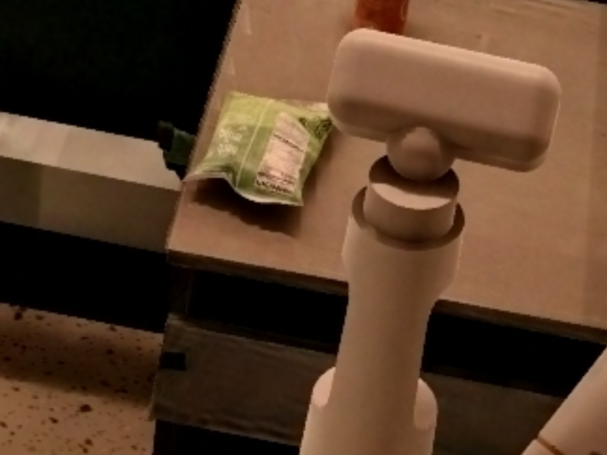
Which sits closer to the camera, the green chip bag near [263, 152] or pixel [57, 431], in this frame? The green chip bag near [263, 152], it seems.
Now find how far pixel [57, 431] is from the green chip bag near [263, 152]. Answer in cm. Approximately 107 centimetres.
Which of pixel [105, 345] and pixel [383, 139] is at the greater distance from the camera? The more distant is pixel [105, 345].
